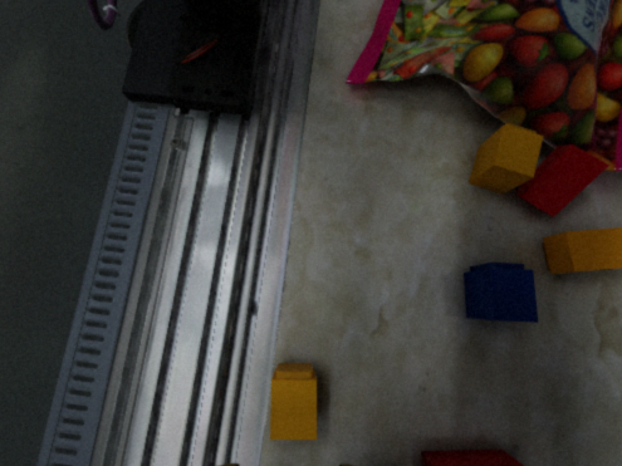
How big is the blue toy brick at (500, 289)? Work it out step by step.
Actual size: about 4.3 cm
Edges: (500, 262), (500, 319)
Size in the image = 319 - 262 = 57 px
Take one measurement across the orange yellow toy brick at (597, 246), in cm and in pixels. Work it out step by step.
Actual size: about 3.2 cm
Edges: (596, 229), (600, 270)
Size in the image = sqrt((600 - 596)^2 + (270 - 229)^2) = 41 px
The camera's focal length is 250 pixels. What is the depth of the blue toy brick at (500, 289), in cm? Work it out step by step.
Distance from the camera = focal length * actual size / size in the image = 250 * 4.3 / 57 = 18.9 cm
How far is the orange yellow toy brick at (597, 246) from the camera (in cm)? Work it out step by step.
Distance from the camera = focal length * actual size / size in the image = 250 * 3.2 / 41 = 19.5 cm
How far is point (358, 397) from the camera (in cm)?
20.4
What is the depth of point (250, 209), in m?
0.250
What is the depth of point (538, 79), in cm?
19.5
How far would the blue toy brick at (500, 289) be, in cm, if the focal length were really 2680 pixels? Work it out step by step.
Distance from the camera = focal length * actual size / size in the image = 2680 * 4.3 / 57 = 202.2 cm
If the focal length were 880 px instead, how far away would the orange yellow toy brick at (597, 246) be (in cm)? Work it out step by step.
Distance from the camera = focal length * actual size / size in the image = 880 * 3.2 / 41 = 68.7 cm
